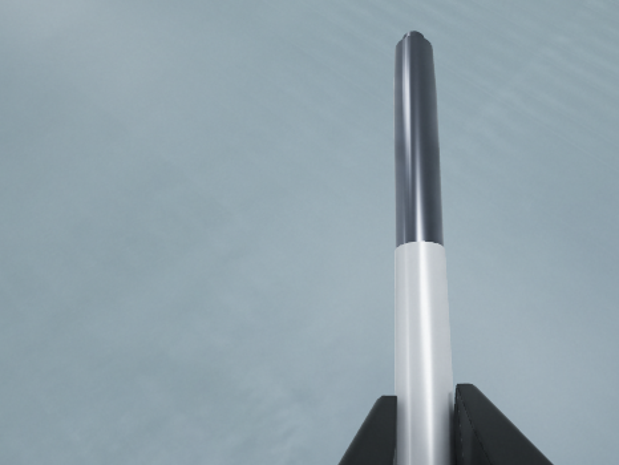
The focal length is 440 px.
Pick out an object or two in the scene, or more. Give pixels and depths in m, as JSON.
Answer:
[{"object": "marker pen", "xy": [433, 460], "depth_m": 0.066}]

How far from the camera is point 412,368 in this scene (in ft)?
0.239

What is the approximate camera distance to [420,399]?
7.0 centimetres

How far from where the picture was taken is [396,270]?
8.3 cm

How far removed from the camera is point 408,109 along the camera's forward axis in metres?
0.095

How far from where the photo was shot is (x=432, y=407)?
0.069m

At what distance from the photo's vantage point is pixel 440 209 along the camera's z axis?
3.37 inches
